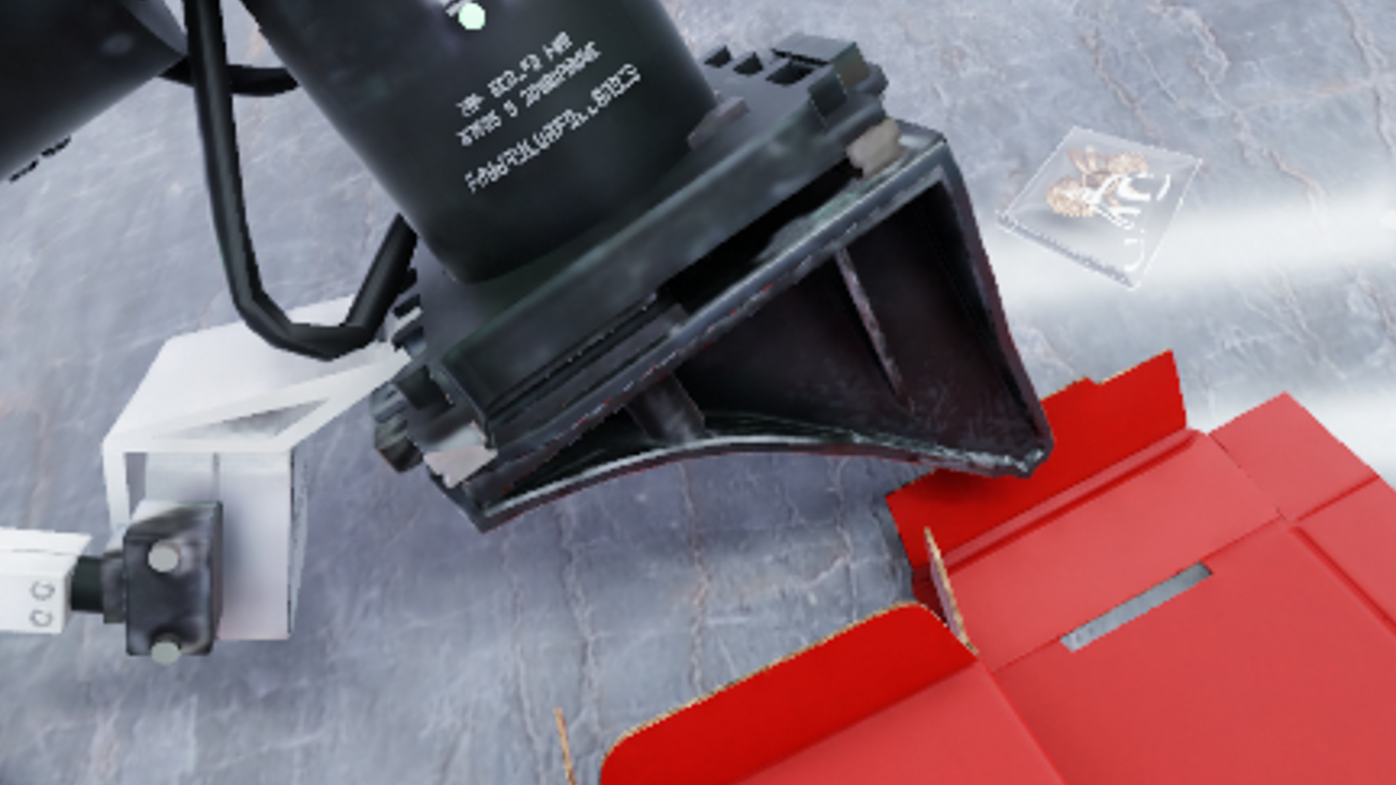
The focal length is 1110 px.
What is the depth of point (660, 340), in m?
0.174
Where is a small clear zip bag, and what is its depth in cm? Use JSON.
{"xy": [1110, 224], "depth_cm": 29.3}
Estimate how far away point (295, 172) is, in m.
0.405
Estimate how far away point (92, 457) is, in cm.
33.6
